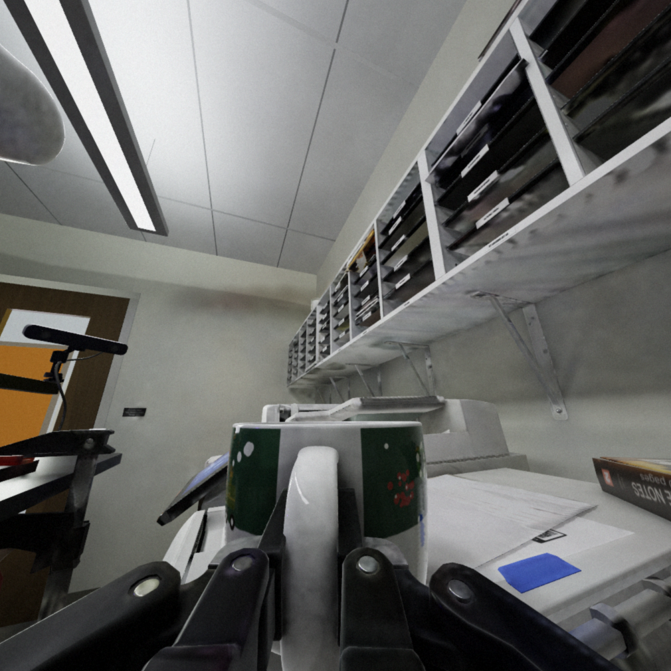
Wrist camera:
Now determine: the surface at (x=95, y=463) or the white paper sheet near (x=519, y=573), which is farther from the camera? Tell me briefly. Probably the surface at (x=95, y=463).
Tell me how far into the scene the surface at (x=416, y=373) sits, measured from the camera. No need to be exact. Answer in a sentence. The camera is 38 inches from the surface at (x=416, y=373).
The surface at (x=95, y=463) is how far from the white paper sheet near (x=519, y=573)? No need to be exact. Tell me briefly. About 16 inches apart.
Compute the depth of the surface at (x=404, y=185) in camera coordinates. No need to be exact. Tell me briefly. About 30 inches from the camera.
Is the surface at (x=177, y=77) less than 40 inches out from the lens? Yes or no? no
i need the depth for the surface at (x=288, y=413)
No need to be exact. Tell me briefly. Somewhere near 29 inches.
What is the true 3D distance from the surface at (x=416, y=373) to the surface at (x=404, y=185)? No need to be exact. Tell me briefly. Close to 26 inches.
